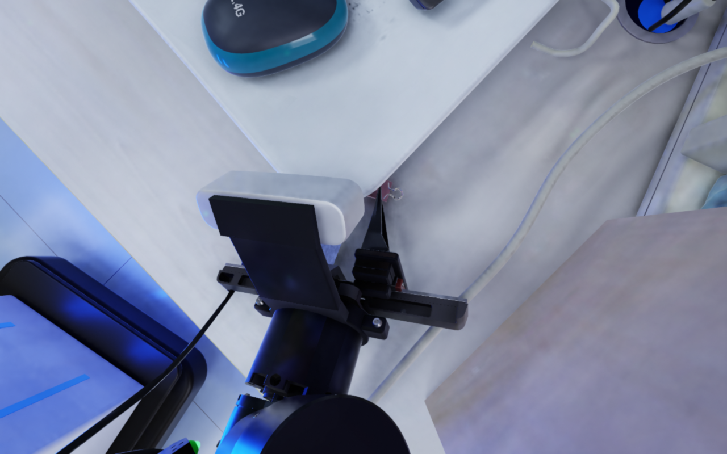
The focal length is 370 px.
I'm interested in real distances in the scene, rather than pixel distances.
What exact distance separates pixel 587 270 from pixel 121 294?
3.820 ft

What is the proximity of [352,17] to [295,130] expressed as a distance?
3.46 inches

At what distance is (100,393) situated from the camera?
2.511 ft

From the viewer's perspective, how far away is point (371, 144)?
249mm

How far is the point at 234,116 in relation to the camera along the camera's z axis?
253 millimetres

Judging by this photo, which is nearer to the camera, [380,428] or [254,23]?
[380,428]

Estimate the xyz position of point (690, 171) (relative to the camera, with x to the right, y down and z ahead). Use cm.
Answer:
(23.4, -4.0, 26.6)

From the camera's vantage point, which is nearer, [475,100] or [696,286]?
[696,286]

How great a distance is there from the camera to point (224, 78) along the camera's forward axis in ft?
0.835

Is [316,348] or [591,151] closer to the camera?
[316,348]

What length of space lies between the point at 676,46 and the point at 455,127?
0.194m

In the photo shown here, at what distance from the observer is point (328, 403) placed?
132 millimetres

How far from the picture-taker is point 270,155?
250mm

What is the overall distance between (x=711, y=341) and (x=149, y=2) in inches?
14.41

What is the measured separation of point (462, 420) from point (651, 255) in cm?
14.7

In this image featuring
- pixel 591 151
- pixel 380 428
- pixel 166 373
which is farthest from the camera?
pixel 591 151

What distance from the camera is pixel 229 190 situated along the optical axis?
0.557ft

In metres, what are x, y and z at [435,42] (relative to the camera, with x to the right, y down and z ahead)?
(0.049, -0.126, 0.253)

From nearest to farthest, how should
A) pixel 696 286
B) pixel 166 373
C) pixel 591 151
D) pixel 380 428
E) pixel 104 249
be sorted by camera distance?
pixel 380 428 < pixel 696 286 < pixel 166 373 < pixel 591 151 < pixel 104 249

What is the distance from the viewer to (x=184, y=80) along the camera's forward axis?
1.042 ft

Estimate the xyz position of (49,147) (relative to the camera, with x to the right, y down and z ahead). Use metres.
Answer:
(-0.268, -0.067, 0.316)

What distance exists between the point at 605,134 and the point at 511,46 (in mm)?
118

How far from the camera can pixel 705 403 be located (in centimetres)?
12.5
